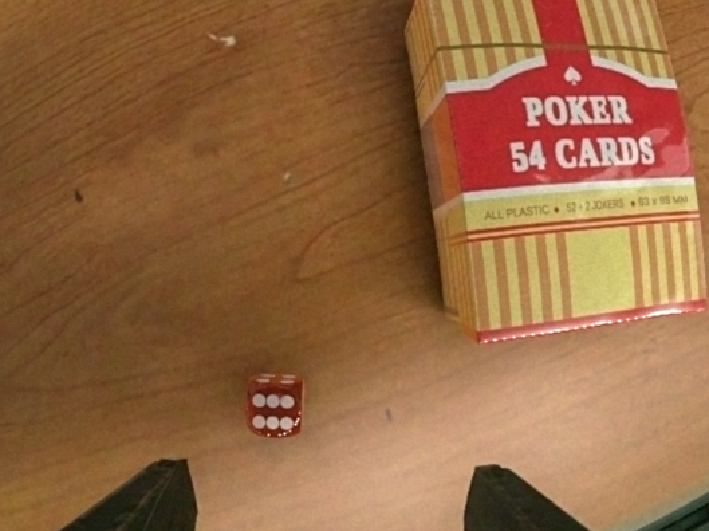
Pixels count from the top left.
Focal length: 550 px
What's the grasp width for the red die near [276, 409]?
0.016 m
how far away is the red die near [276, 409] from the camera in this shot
0.151 m
